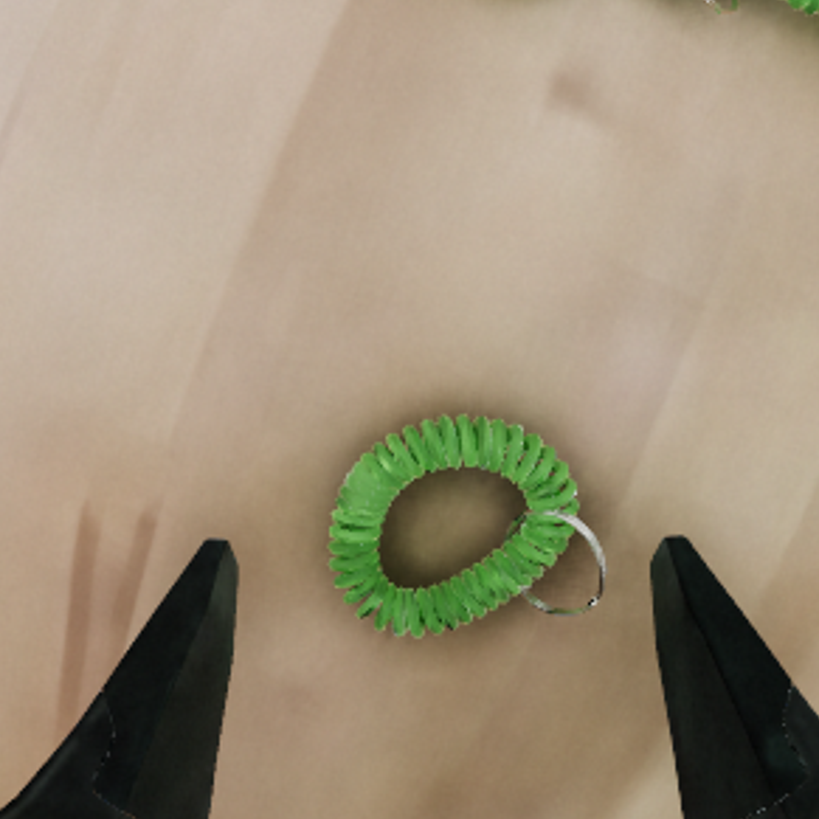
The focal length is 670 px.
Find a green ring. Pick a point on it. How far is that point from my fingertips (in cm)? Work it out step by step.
Where the fingertips would meet: at (448, 561), depth ~ 11.1 cm
Green ring: at (443, 600), depth ~ 13.1 cm
Forward = object depth - fingertip depth = 13.1 - 11.1 = 2.0 cm
Right of the fingertips ~ 0.0 cm
Down from the fingertips ~ 1.4 cm
Total distance = sqrt(forward**2 + right**2 + down**2) = sqrt(2.0**2 + 0.0**2 + 1.4**2) = 2.4 cm
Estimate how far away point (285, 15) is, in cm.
12.7
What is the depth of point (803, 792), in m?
0.06
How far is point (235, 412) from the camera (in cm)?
13.7
